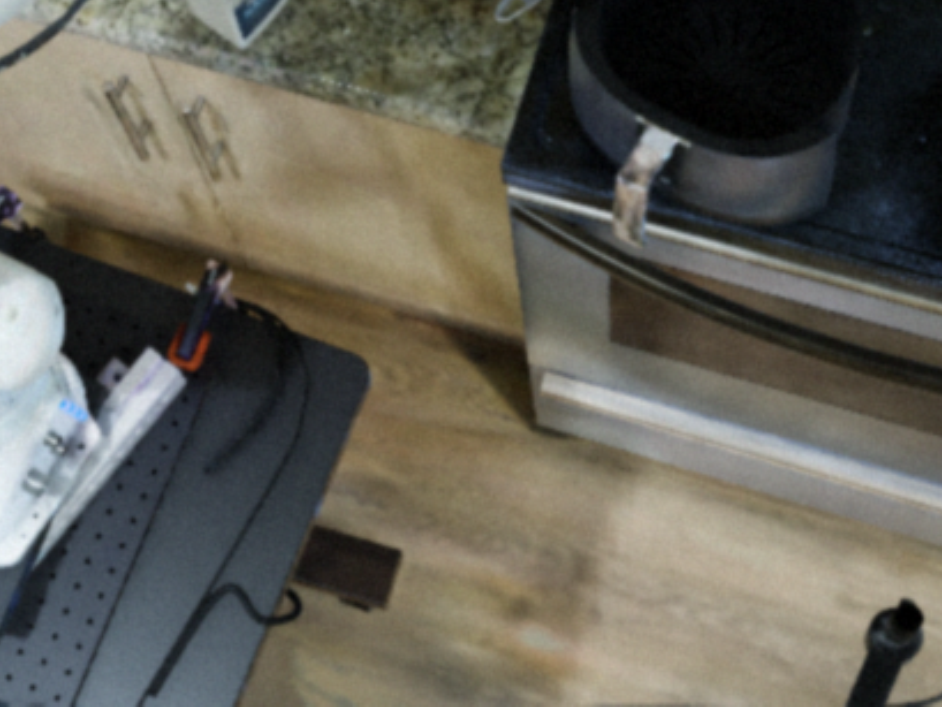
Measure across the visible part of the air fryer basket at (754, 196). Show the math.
True size ≈ 24.9 cm
Edge pixels: (571, 100), (863, 49)
Size in pixels = sqrt((863 - 571)^2 + (100 - 49)^2) = 296 px
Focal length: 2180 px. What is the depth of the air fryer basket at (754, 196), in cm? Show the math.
Depth = focal length * true size / size in pixels = 2180 * 24.9 / 296 = 183.4 cm
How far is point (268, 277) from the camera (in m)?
3.023
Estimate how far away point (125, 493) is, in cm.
209.0
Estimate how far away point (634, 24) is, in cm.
198.2
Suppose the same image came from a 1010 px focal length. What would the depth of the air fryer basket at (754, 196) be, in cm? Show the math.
Depth = focal length * true size / size in pixels = 1010 * 24.9 / 296 = 85.0 cm
